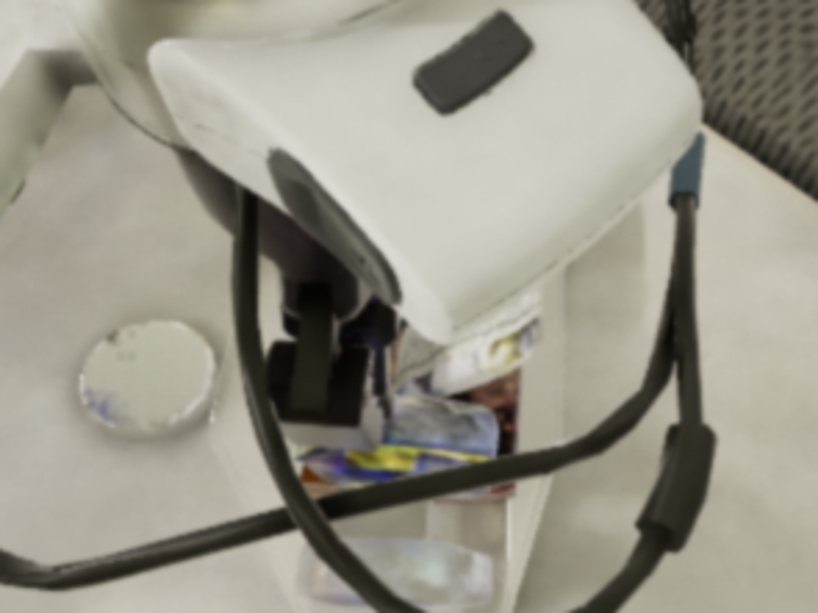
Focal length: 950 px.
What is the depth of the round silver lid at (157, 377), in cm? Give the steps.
Real span ≈ 6.3 cm
Edges: (86, 413), (210, 351)
Apparent span = √((210 - 86)² + (413 - 351)²) = 139 px
Depth = focal length × real span / apparent span = 950 × 6.3 / 139 = 43.1 cm
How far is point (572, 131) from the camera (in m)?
0.15
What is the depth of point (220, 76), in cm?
14.9
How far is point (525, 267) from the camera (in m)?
0.15
